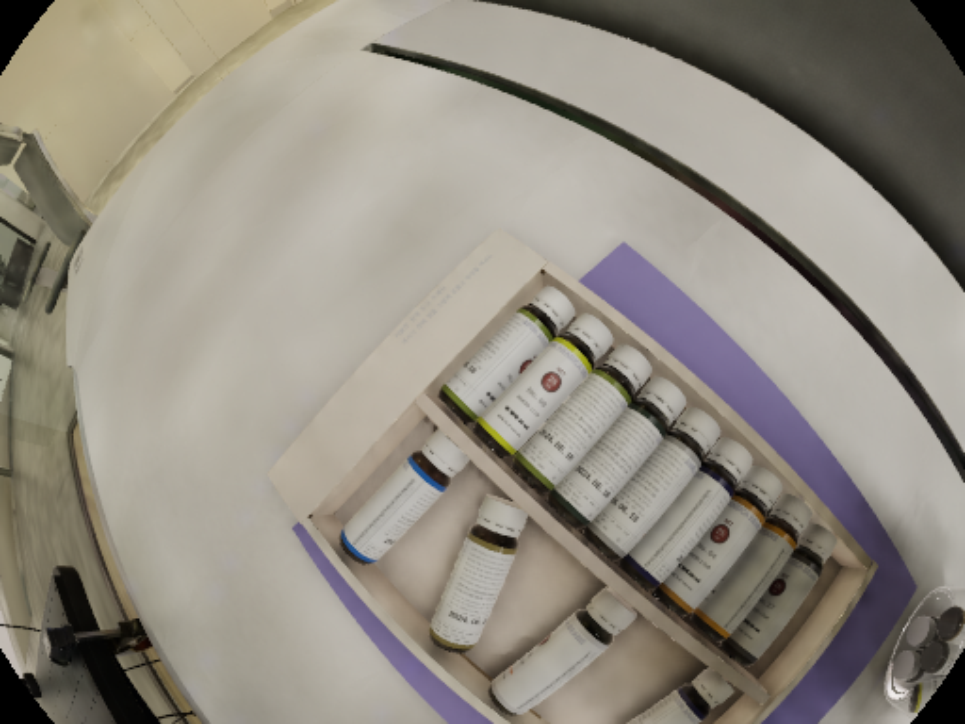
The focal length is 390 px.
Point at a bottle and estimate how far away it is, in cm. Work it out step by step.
Position in the image: (492, 361)
Opposite edges: (452, 411), (544, 315)
Size in pixels = √((544 − 452)² + (411 − 315)²) = 133 px
Real size ≈ 6.3 cm
Distance = focal length × real size ÷ size in pixels = 390 × 6.3 ÷ 133 = 18.5 cm
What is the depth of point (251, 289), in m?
0.260
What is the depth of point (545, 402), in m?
0.171
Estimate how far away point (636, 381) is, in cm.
16.8
